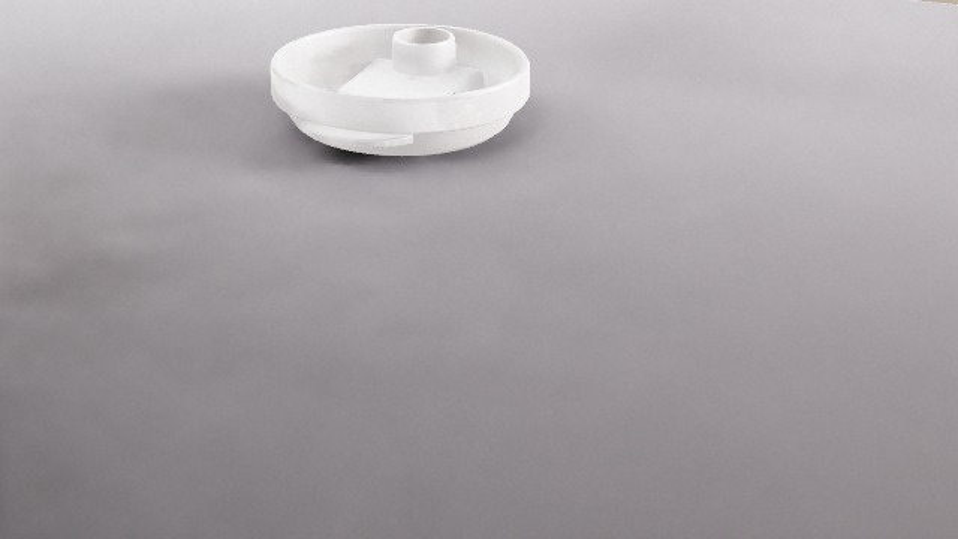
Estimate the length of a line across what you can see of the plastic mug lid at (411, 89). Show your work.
Physical span ≈ 8.3 cm
Opposite edges: (271, 89), (529, 89)
Span in pixels = 529 - 271 = 258 px
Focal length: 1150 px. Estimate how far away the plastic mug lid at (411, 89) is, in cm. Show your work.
Depth = focal length · physical span / span in pixels = 1150 · 8.3 / 258 = 37.0 cm
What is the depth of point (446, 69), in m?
0.41
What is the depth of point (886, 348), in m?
0.27
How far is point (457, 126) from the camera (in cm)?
35.7
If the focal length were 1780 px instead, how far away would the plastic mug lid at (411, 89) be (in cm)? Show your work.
Depth = focal length · physical span / span in pixels = 1780 · 8.3 / 258 = 57.3 cm
